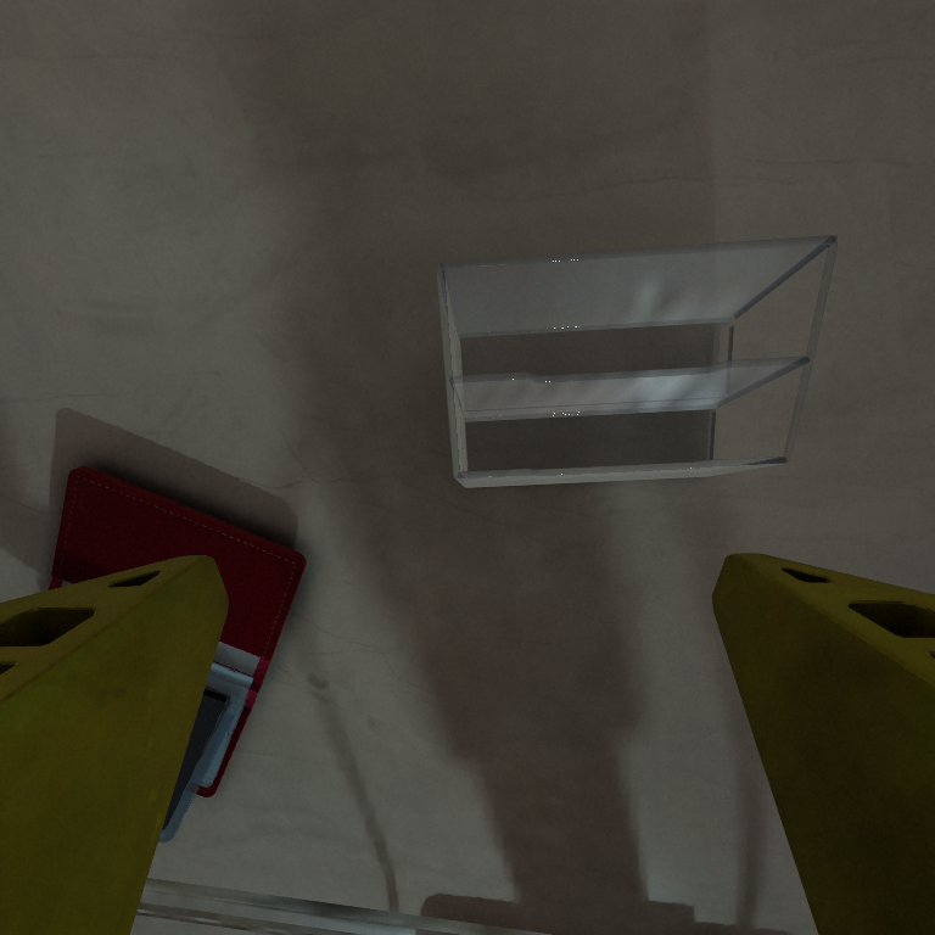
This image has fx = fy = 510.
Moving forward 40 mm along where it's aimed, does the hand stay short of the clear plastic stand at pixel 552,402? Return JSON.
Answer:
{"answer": true}
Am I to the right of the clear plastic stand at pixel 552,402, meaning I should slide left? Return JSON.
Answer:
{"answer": false}
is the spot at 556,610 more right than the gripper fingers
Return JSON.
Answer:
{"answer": true}
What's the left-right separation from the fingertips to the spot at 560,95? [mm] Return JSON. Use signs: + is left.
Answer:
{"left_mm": -34}
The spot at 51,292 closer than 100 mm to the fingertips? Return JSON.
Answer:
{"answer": false}
